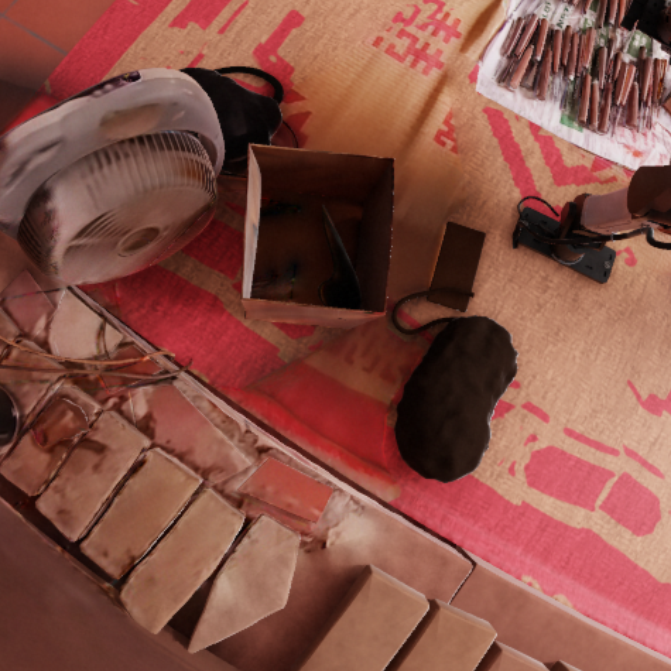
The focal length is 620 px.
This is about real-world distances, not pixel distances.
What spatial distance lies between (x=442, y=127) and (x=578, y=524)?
0.761 m

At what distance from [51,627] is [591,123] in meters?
1.204

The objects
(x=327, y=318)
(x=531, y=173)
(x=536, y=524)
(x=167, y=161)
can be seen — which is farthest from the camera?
(x=531, y=173)

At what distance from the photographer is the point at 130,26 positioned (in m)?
1.077

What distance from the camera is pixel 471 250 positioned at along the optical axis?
1.046 meters

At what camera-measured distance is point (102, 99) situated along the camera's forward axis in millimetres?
647

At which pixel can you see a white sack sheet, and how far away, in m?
(639, 150), 1.083 m

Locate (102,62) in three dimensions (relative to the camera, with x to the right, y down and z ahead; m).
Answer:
(-0.461, -0.529, 1.066)

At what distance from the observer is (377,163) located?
85.1 cm

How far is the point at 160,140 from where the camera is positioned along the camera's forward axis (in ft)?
2.439

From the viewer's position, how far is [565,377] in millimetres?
1036

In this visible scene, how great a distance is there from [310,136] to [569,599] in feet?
3.139

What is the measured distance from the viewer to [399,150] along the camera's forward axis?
1064mm

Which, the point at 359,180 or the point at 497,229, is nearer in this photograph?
the point at 359,180

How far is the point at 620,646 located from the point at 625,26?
966mm

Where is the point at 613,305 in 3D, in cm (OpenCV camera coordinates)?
(51.1, -4.4, 105.3)

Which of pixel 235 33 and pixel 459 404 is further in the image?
pixel 235 33

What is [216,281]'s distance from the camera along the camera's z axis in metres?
1.035

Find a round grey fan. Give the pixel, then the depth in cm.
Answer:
(74, 178), 70.0 cm
